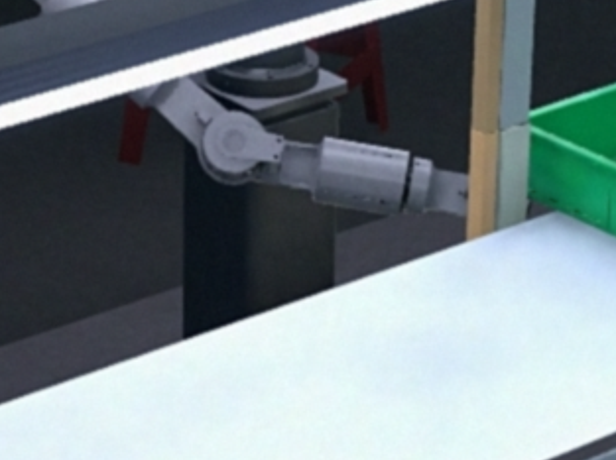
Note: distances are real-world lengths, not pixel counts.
the spot at (164, 435) / the spot at (231, 459) distance - 0.08 metres
the spot at (569, 293) / the spot at (339, 331) distance - 0.25 metres
the spot at (544, 309) / the spot at (581, 136) distance - 0.35 metres
viewer distance to the spot at (164, 435) - 3.43 metres
camera range to the spot at (231, 459) - 3.39 metres
camera range to the spot at (544, 309) - 3.69 metres
